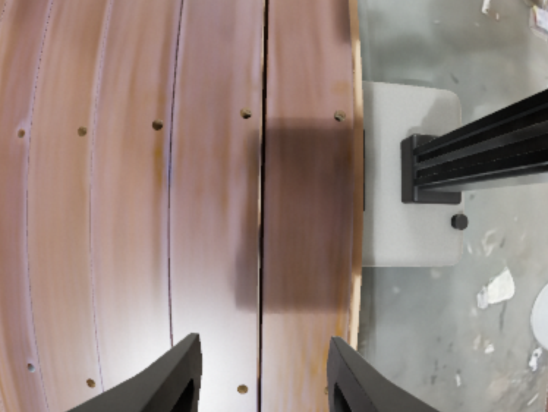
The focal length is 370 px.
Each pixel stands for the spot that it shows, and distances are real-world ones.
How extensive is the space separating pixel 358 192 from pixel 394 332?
1003 mm

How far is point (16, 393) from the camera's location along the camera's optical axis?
0.157 meters

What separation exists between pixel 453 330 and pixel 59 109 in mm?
1209

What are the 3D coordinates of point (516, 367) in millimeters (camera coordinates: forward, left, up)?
(1042, -890, -571)

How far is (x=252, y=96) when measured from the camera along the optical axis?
16.0 cm

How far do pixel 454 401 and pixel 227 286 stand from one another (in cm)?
126.5

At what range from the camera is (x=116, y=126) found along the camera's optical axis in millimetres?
160

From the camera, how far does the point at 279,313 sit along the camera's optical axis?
15.9 cm

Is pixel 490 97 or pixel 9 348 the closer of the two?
pixel 9 348

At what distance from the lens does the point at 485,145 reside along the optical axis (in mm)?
473

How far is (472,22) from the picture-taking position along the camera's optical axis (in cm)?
106.7

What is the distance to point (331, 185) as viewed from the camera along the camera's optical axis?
0.524ft

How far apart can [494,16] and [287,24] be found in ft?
4.475

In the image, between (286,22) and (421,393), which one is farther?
(421,393)

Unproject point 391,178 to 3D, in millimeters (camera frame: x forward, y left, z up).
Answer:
(857, -285, 69)

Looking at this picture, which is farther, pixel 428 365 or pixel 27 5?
pixel 428 365

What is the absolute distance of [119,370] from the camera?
6.20 inches
